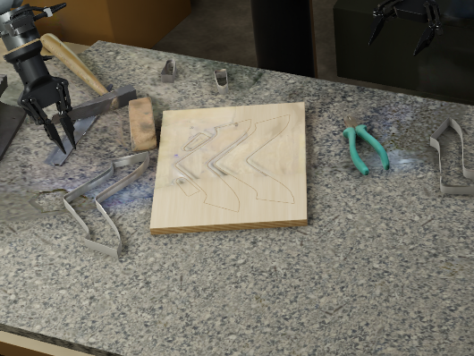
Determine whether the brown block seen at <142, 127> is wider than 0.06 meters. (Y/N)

N

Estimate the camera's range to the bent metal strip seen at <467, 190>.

2.24 meters

